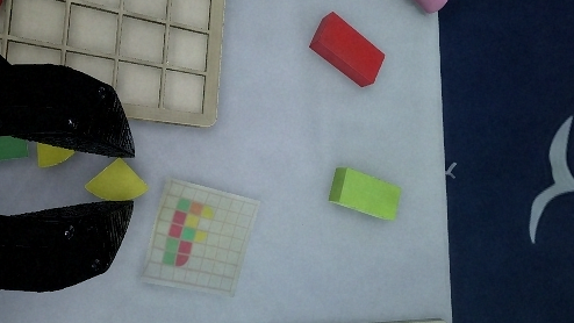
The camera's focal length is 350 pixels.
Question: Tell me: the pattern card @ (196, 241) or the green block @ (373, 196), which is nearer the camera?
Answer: That would be the pattern card.

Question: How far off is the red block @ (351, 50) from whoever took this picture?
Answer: Somewhere near 289 mm.

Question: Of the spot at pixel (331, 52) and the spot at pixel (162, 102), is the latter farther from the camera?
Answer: no

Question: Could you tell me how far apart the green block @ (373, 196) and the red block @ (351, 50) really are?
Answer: It's about 117 mm.

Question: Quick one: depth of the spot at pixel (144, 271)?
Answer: It's roughly 215 mm from the lens.

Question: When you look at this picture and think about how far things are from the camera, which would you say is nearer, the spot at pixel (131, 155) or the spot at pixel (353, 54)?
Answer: The spot at pixel (131, 155) is closer.

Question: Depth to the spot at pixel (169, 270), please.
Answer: Approximately 223 mm.

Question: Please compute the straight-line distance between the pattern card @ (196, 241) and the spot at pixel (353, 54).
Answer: Just about 187 mm.

